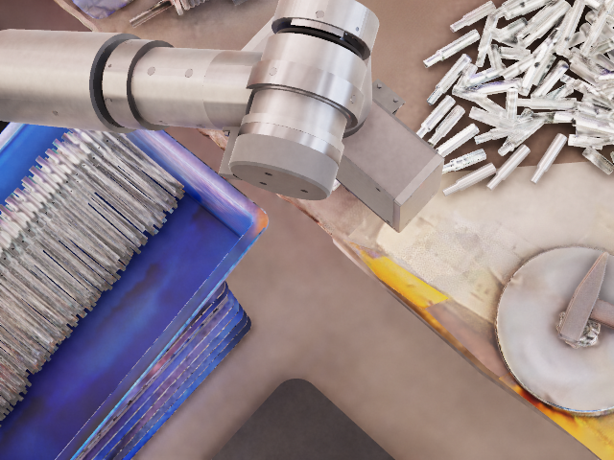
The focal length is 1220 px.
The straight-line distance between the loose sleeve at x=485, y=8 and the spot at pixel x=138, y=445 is 0.74m.
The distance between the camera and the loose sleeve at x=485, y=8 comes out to 0.99m.
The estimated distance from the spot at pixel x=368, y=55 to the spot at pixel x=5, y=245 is 0.63m.
